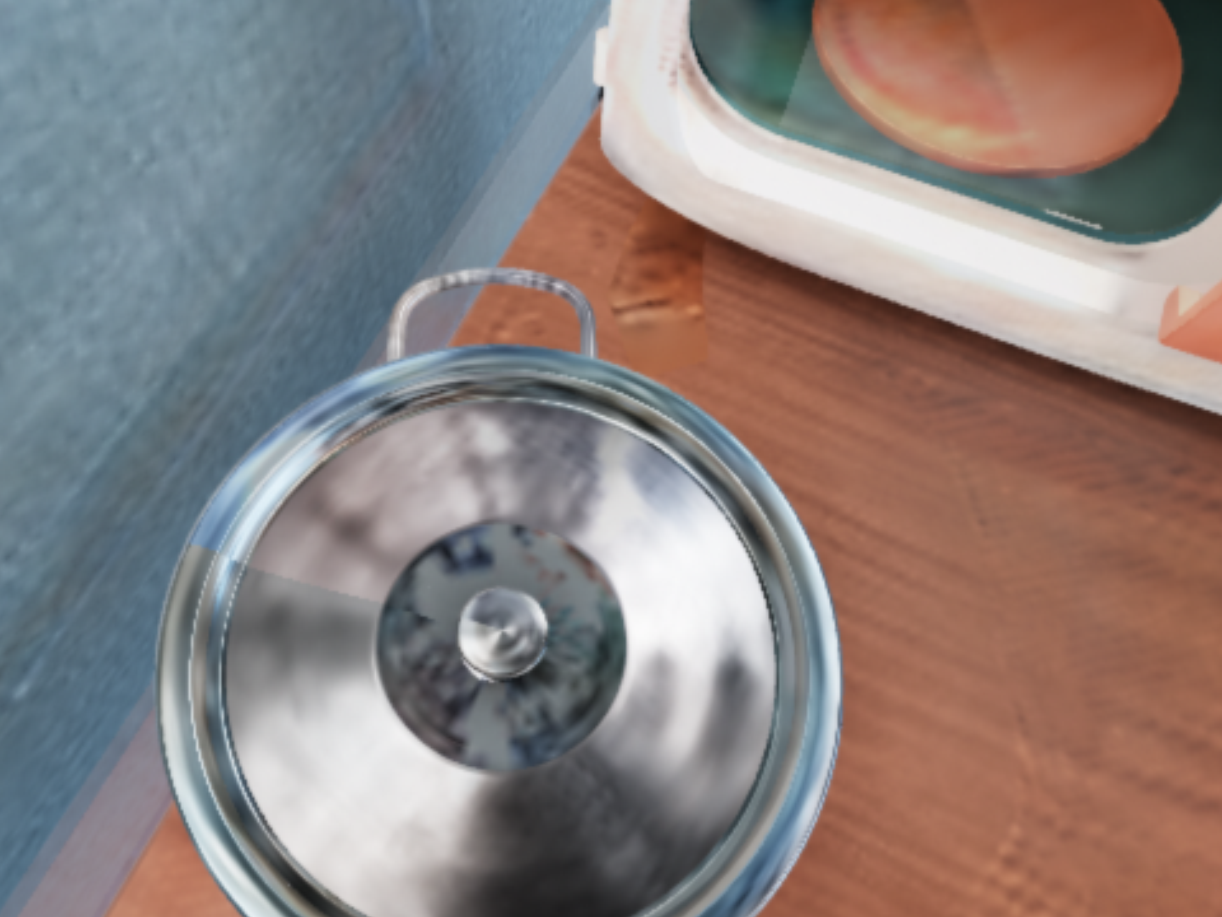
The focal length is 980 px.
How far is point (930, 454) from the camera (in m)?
0.22
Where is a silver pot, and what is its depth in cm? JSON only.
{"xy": [418, 289], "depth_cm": 17.2}
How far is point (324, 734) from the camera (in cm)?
13.8
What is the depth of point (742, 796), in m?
0.14
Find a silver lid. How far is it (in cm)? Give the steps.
Pixel: (602, 610)
Edges: (155, 683), (842, 683)
Size in the image = 842 - 155 = 687 px
Real size: about 9.8 cm
Distance from the camera = focal length * real size / size in the image = 980 * 9.8 / 687 = 14.0 cm
